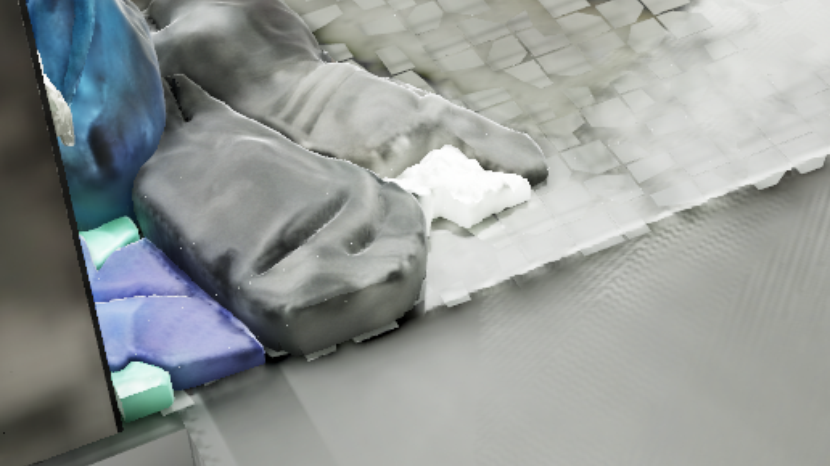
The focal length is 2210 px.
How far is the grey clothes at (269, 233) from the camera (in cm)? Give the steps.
Physical size ≈ 32.5 cm
Endpoints: (140, 167), (413, 306)
Size in pixels = √((413 − 140)² + (306 − 167)²) = 306 px
Distance = focal length × physical size / size in pixels = 2210 × 32.5 / 306 = 234.7 cm
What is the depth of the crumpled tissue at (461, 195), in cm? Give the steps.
Physical size ≈ 8.6 cm
Endpoints: (440, 149), (475, 223)
Size in pixels = √((475 − 440)² + (223 − 149)²) = 82 px
Distance = focal length × physical size / size in pixels = 2210 × 8.6 / 82 = 231.8 cm
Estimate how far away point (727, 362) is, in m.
2.110
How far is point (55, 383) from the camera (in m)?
2.040
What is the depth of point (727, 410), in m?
2.066
